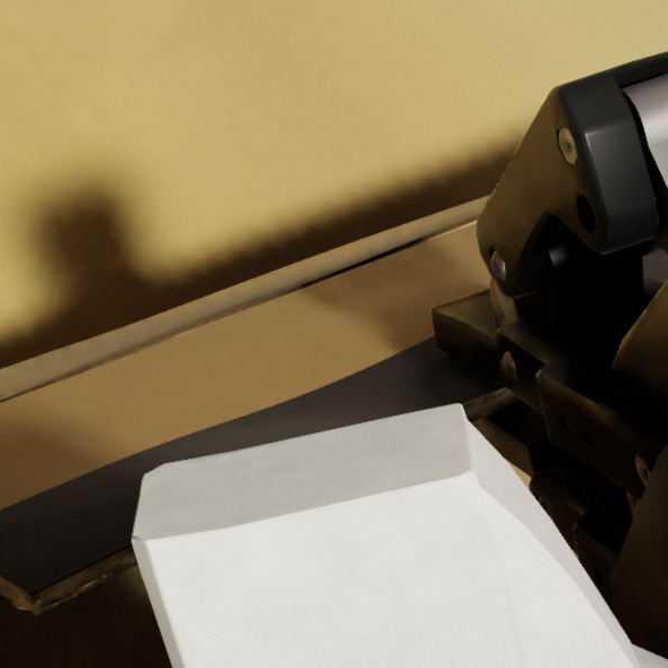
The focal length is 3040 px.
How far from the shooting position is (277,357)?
53.0cm

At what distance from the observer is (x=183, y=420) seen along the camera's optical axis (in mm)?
508

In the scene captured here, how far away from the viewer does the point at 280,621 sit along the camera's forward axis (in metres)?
0.314

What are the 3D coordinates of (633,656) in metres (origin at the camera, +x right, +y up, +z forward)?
(0.033, -0.035, 0.331)

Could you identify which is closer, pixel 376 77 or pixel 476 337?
pixel 476 337

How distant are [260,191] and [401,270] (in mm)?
275

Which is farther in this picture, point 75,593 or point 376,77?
point 376,77

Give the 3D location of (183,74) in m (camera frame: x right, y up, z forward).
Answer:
(-0.041, 0.071, 0.829)

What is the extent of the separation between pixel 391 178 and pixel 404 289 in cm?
30.7

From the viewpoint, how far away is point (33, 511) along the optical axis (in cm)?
47.8

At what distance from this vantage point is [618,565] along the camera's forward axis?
38.4 centimetres

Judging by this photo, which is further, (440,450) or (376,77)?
(376,77)

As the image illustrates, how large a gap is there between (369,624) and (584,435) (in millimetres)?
124

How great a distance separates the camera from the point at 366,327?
536mm

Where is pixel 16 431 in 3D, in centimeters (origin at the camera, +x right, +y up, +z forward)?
(-5.4, -1.7, 51.8)

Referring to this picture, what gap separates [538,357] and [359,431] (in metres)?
0.131

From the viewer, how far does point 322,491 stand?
314 millimetres

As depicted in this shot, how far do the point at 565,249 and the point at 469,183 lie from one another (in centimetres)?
41.7

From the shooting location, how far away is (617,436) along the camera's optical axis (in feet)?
1.376

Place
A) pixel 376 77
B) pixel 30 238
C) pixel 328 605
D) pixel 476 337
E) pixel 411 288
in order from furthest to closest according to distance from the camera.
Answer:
1. pixel 376 77
2. pixel 30 238
3. pixel 411 288
4. pixel 476 337
5. pixel 328 605

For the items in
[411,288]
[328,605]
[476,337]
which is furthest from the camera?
[411,288]

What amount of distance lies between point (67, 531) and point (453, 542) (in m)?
0.164

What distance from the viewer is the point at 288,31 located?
0.846 meters
